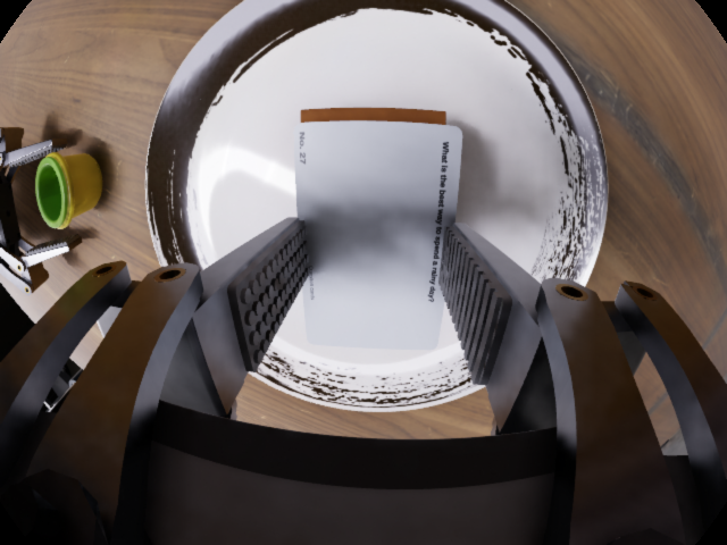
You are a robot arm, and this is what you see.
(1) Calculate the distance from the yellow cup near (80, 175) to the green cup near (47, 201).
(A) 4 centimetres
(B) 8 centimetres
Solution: A
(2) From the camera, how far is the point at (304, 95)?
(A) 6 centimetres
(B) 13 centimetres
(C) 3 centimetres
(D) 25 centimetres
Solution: B
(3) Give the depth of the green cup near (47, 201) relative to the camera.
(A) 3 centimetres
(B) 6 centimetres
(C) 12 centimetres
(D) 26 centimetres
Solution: C
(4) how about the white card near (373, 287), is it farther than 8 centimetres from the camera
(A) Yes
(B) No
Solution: A
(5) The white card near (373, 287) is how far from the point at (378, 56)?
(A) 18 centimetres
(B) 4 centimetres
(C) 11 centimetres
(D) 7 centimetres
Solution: C
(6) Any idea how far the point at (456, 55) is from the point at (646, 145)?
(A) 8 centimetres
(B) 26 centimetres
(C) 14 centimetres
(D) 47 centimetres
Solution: C
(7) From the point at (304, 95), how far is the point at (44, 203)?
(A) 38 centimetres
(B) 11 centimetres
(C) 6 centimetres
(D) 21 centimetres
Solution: D
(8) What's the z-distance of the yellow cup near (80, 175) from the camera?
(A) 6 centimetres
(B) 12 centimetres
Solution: B
